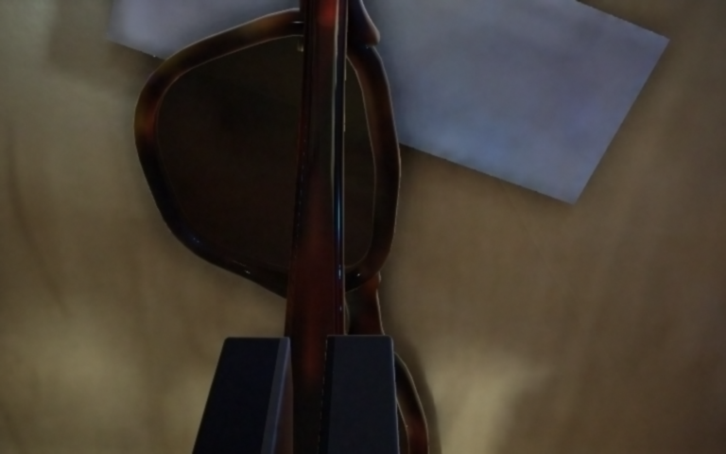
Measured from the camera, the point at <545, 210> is fourteen centimetres away.
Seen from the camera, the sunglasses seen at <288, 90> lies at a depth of twelve centimetres.
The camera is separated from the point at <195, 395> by sixteen centimetres.
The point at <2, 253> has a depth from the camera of fifteen centimetres.
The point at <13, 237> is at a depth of fifteen centimetres.
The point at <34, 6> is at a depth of twelve centimetres.
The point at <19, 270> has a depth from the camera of fifteen centimetres.
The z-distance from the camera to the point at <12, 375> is sixteen centimetres.
